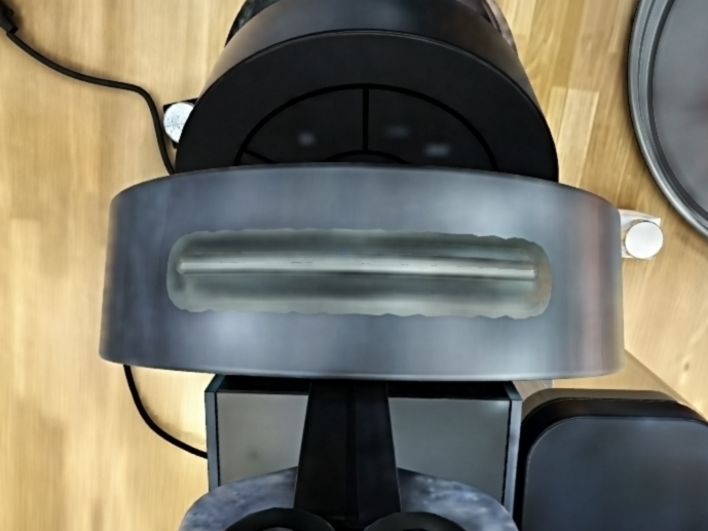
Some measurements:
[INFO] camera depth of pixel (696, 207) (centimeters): 48.6
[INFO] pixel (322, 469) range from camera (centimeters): 6.4
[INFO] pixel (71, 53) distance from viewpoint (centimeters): 48.1
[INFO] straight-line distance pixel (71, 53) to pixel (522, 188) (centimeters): 50.5
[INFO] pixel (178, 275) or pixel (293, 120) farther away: pixel (293, 120)
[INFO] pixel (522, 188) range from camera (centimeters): 9.0
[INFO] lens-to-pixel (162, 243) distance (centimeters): 9.5
